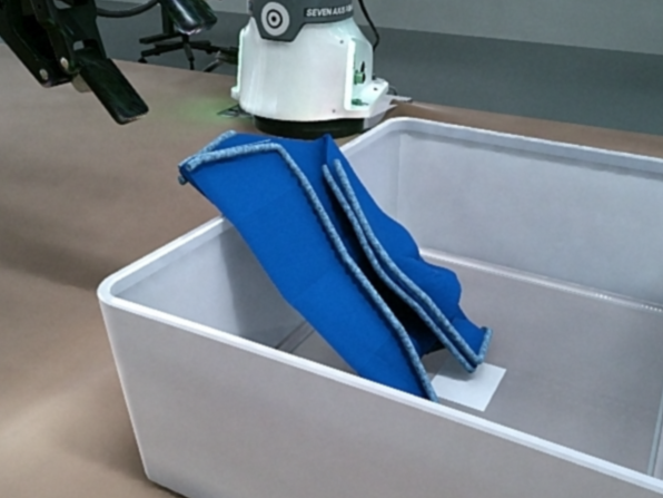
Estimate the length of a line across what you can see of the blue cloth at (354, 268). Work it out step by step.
Physical size ~ 17.0 cm
Endpoints: (230, 131), (430, 353)
Size in the image = sqrt((430 - 230)**2 + (353 - 131)**2) = 299 px
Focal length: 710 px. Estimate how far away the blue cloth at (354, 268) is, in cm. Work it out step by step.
Distance from the camera = focal length * physical size / size in the image = 710 * 17.0 / 299 = 40.4 cm
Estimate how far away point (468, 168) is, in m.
0.527
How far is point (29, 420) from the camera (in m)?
0.375
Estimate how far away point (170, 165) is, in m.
0.736
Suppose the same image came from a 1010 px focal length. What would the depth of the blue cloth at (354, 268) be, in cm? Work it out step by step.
Distance from the camera = focal length * physical size / size in the image = 1010 * 17.0 / 299 = 57.4 cm
